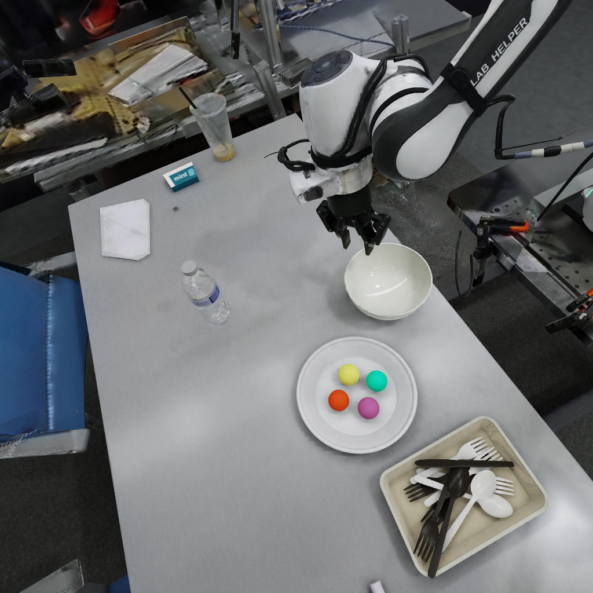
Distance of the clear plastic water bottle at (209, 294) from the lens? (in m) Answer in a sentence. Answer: Along the camera's viewing axis, the clear plastic water bottle at (209, 294) is 0.754 m out.
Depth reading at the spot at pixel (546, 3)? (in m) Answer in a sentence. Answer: The camera sees the spot at pixel (546, 3) at a depth of 0.362 m.
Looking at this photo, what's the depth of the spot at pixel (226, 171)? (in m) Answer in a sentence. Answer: The camera is separated from the spot at pixel (226, 171) by 1.129 m.
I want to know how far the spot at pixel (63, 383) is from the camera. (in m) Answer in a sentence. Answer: The depth of the spot at pixel (63, 383) is 1.006 m.
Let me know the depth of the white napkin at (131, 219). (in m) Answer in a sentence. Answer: Along the camera's viewing axis, the white napkin at (131, 219) is 1.071 m out.
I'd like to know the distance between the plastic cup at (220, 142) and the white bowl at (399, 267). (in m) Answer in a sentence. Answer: distance from the plastic cup at (220, 142) to the white bowl at (399, 267) is roughly 0.626 m
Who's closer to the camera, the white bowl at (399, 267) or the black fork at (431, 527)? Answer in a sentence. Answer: Comparing the white bowl at (399, 267) with the black fork at (431, 527), the nearer to the camera is the black fork.
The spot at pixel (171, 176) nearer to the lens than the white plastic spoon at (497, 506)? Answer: No.
